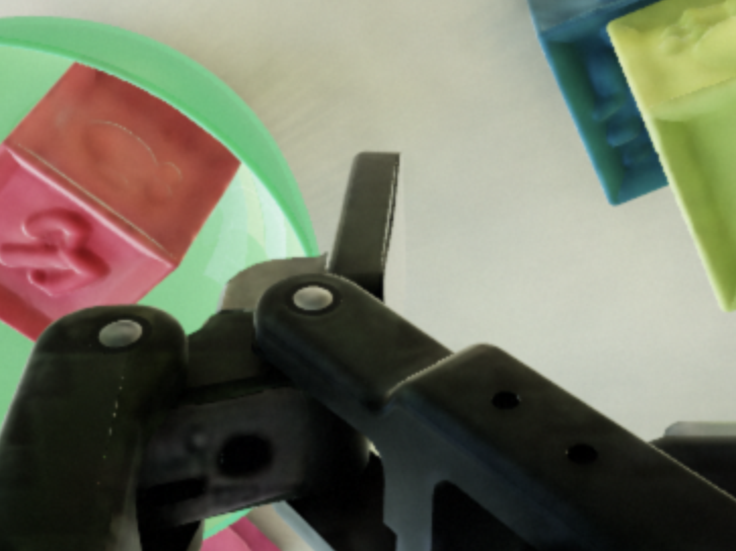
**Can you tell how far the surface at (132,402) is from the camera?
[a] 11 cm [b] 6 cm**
a

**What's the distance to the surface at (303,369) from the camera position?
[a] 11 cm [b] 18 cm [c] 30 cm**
a

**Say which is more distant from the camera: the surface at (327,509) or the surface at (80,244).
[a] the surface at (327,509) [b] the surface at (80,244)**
b

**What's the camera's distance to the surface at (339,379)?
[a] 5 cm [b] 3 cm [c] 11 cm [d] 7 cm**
c

